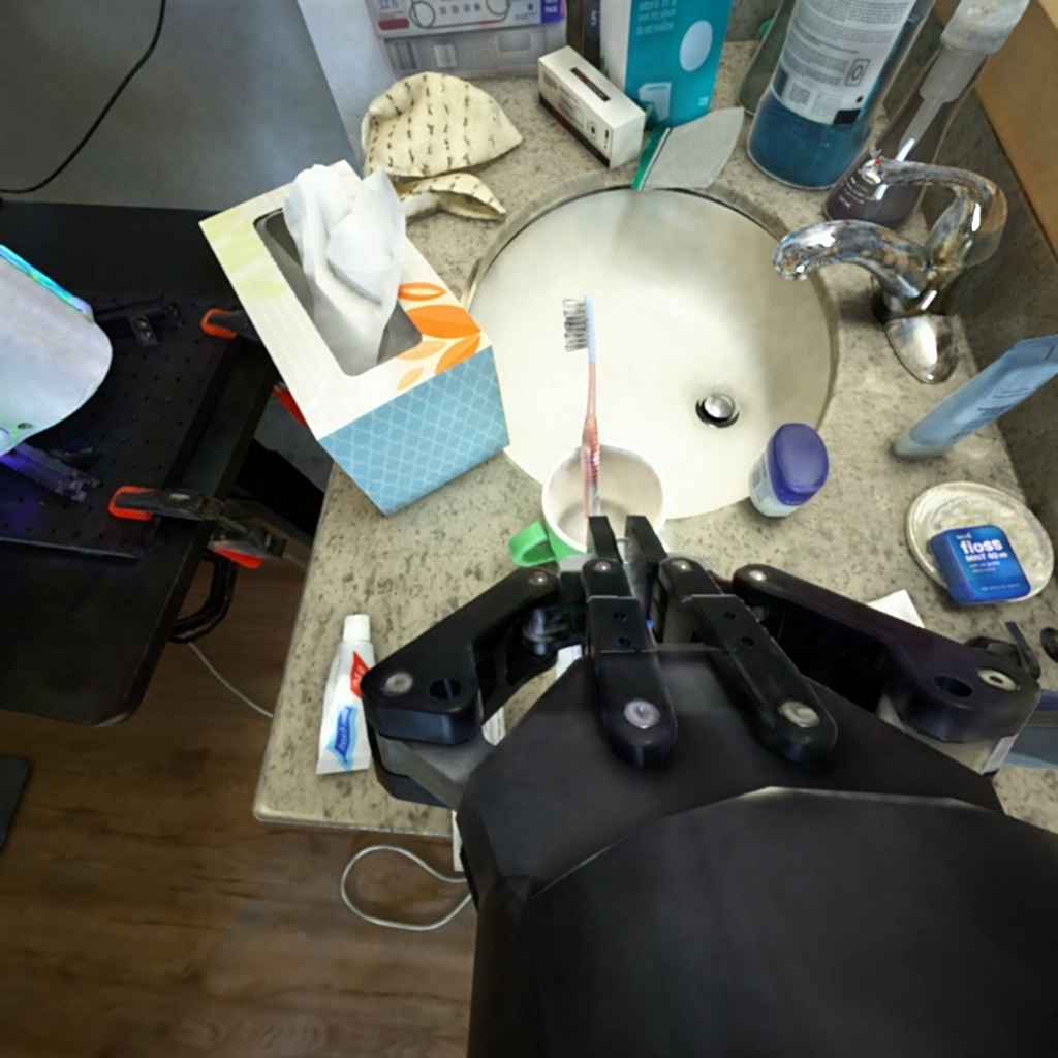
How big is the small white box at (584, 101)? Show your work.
True size: about 16.3 cm
Opposite edges: (538, 60), (639, 152)
Size in pixels = sqrt((639 - 538)^2 + (152 - 60)^2) = 137 px
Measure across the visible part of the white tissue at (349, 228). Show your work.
True size: about 10.8 cm
Opposite edges: (326, 167), (385, 324)
Size in pixels = sqrt((385 - 326)^2 + (324 - 167)^2) = 168 px
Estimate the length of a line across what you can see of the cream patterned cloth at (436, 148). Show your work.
True size: about 16.8 cm
Opposite edges: (361, 148), (512, 148)
Size in pixels = 512 - 361 = 151 px
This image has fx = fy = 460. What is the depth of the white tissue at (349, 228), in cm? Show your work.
Distance from the camera = focal length * true size / size in pixels = 460 * 10.8 / 168 = 29.6 cm
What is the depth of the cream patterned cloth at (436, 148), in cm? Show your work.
Distance from the camera = focal length * true size / size in pixels = 460 * 16.8 / 151 = 51.2 cm
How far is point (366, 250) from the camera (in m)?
0.29
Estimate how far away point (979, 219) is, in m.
0.33
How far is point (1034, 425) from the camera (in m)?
0.34
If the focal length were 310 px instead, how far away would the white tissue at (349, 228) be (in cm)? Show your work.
Distance from the camera = focal length * true size / size in pixels = 310 * 10.8 / 168 = 19.9 cm
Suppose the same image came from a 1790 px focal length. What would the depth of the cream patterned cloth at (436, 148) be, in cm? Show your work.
Distance from the camera = focal length * true size / size in pixels = 1790 * 16.8 / 151 = 199.2 cm
